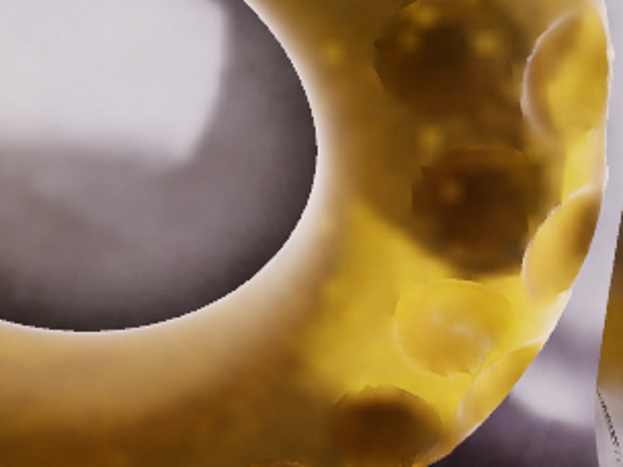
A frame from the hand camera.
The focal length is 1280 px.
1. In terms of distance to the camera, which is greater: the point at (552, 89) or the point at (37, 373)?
the point at (37, 373)
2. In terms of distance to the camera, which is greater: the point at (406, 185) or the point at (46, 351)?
the point at (46, 351)
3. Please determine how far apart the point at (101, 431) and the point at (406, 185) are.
approximately 1.4 inches
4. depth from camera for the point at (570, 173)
approximately 3.6 inches
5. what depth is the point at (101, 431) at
approximately 4.3 inches
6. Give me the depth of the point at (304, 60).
approximately 3.5 inches
